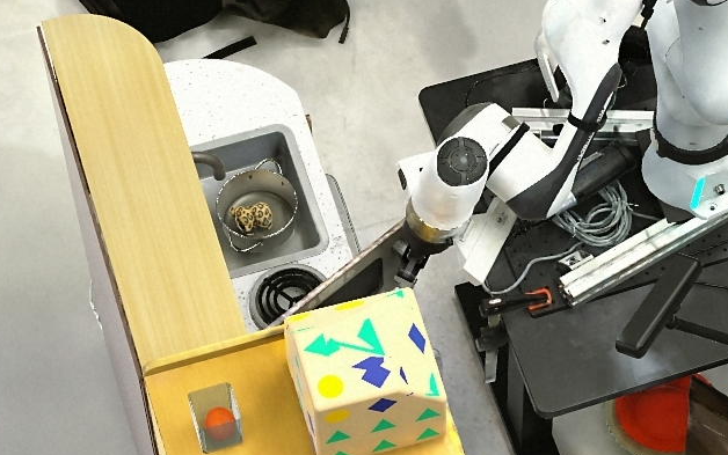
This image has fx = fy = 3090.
The direct distance between the silver aluminium extrusion at (637, 247) and the dark bag at (304, 4) works out to 1.26 meters.
The direct distance between the leopard print plush toy at (260, 218) and the spot at (358, 308) works out to 0.82 meters.
The direct distance between the spot at (305, 386) and the spot at (301, 124) works out to 0.99 meters.
The direct distance between the spot at (42, 288) and the spot at (714, 419) works out to 1.46 meters.
The direct distance between the spot at (95, 382) and the spot at (381, 276) works out to 1.06 meters.
Along the optical axis, the dark bag at (304, 4) is offset behind the silver aluminium extrusion at (637, 247) by 1.06 meters.
The spot at (305, 386) sits 4.05 meters from the camera.
As far as I can tell, the leopard print plush toy at (260, 218) is 4.92 meters from the camera.
